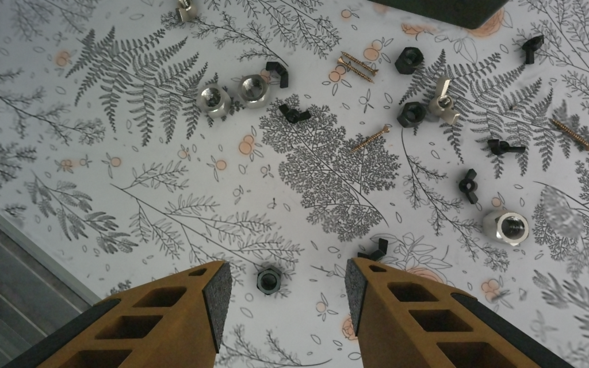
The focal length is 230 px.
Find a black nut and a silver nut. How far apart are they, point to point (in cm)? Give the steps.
Black nut: at (260, 276), depth ~ 16.8 cm
Silver nut: at (256, 81), depth ~ 18.3 cm
Difference in the image plane ~ 15.0 cm
Depth difference = 18.3 - 16.8 = 1.5 cm
Total distance = sqrt(difference in the image plane**2 + depth difference**2) = sqrt(15.0**2 + 1.5**2) = 15.1 cm
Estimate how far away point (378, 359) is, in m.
0.064
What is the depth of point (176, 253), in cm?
18.2
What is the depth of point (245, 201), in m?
0.185
